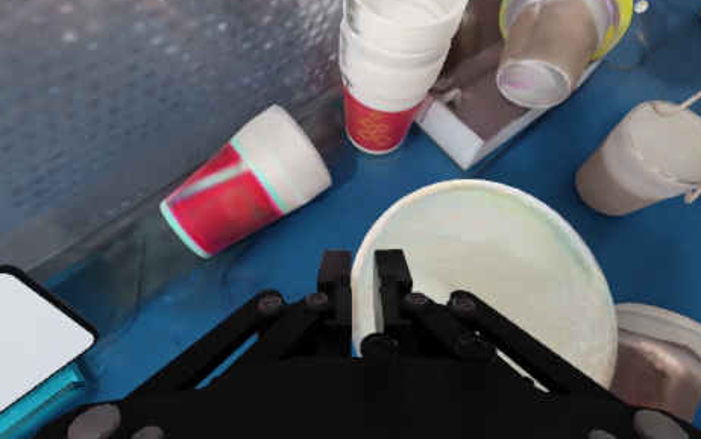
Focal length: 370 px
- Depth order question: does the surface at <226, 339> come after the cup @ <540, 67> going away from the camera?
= no
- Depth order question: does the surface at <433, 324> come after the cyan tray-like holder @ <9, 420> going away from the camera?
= no
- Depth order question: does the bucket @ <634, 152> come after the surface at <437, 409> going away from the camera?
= yes
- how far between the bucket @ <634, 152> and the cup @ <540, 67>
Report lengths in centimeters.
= 8.9
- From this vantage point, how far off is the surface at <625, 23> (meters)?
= 0.276
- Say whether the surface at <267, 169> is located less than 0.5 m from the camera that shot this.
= yes
